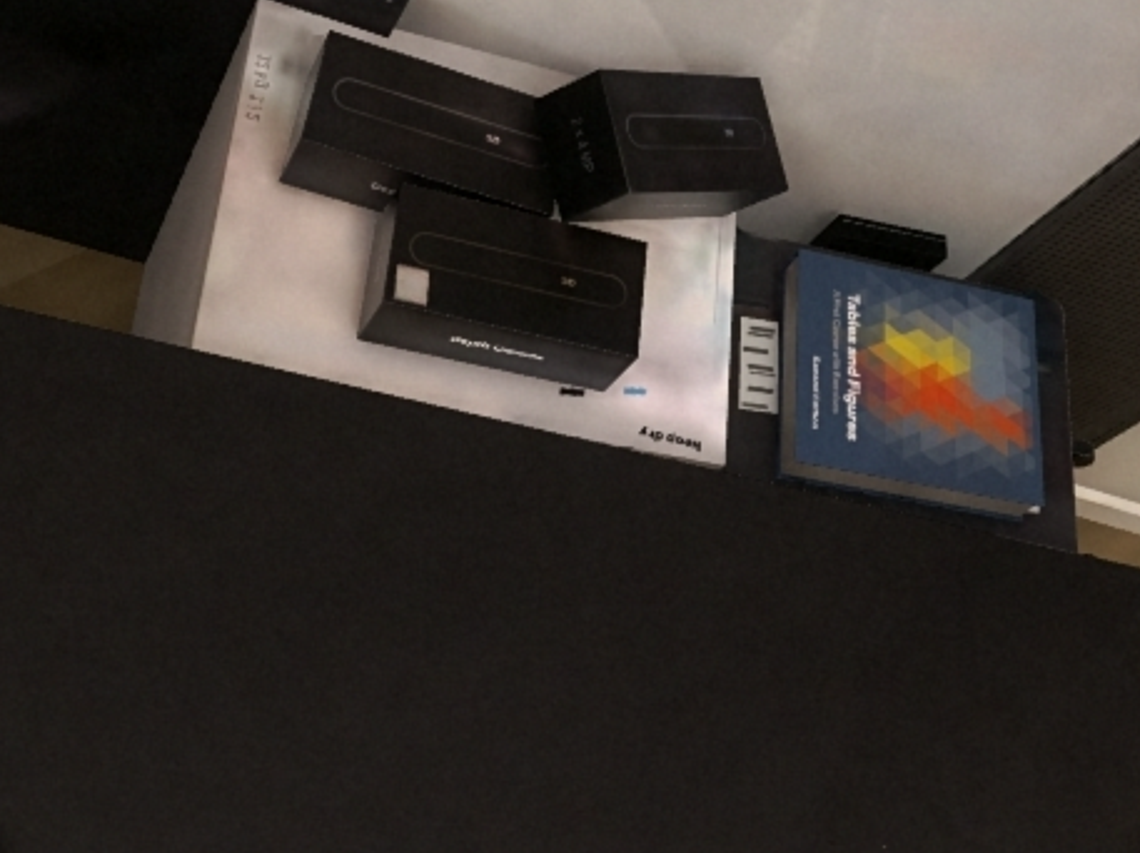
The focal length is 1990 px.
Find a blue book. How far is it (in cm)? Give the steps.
Position in the image: (969, 402)
Opposite edges: (778, 361), (1039, 408)
Size in the image = √((1039 − 778)² + (408 − 361)²) = 265 px
True size ≈ 24.2 cm
Distance = focal length × true size / size in the image = 1990 × 24.2 / 265 = 181.7 cm
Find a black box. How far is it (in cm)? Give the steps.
Position in the image: (470, 278)
Opposite edges: (369, 259), (641, 316)
Size in the image = √((641 − 369)² + (316 − 259)²) = 278 px
True size ≈ 21.0 cm
Distance = focal length × true size / size in the image = 1990 × 21.0 / 278 = 150.3 cm
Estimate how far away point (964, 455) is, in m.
1.727
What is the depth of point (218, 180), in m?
1.556
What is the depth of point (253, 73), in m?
1.576
